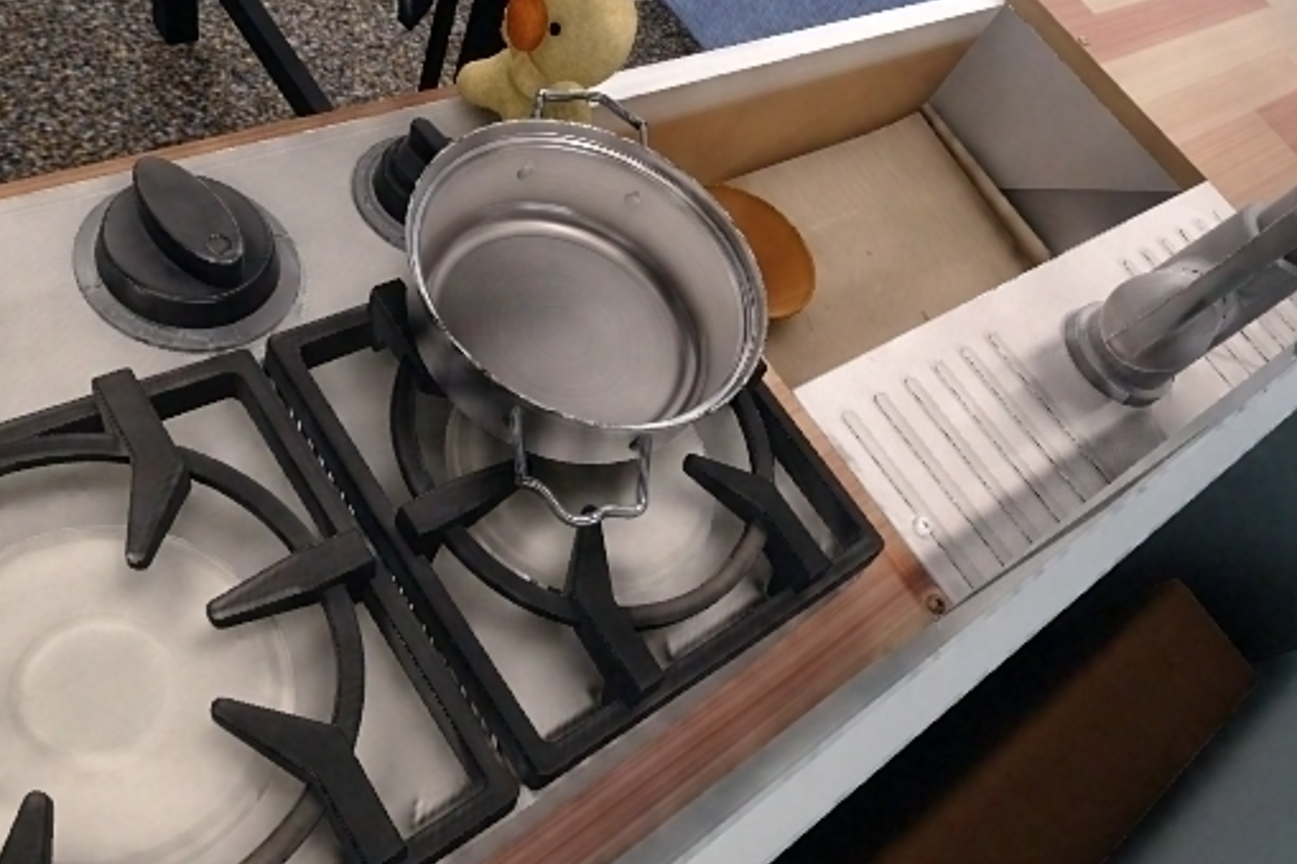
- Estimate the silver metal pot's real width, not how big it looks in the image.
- 9.6 cm
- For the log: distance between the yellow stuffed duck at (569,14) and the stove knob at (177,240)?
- 13.2 cm
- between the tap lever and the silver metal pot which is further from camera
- The tap lever
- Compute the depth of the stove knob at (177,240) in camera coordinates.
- 24.1 cm
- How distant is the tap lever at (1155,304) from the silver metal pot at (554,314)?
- 22.0 cm
